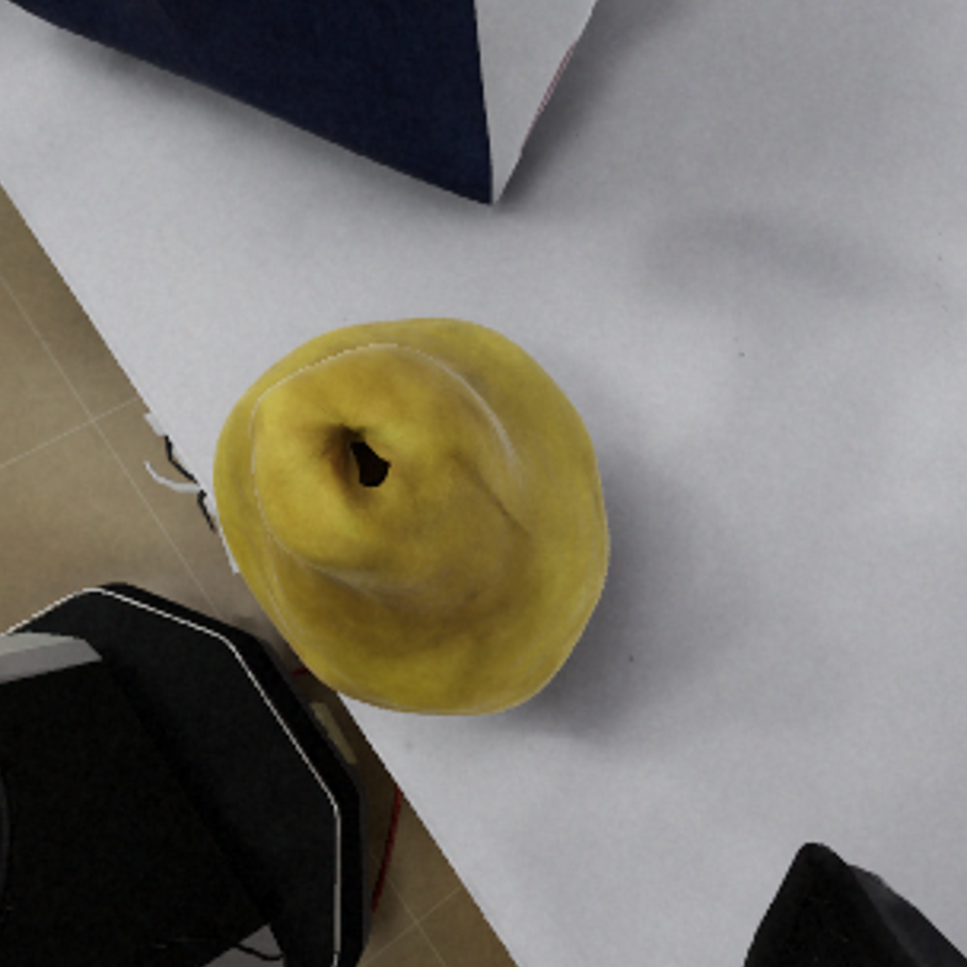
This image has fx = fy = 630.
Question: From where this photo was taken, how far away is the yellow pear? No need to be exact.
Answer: ~8 centimetres

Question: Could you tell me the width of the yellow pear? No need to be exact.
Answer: ~6 centimetres

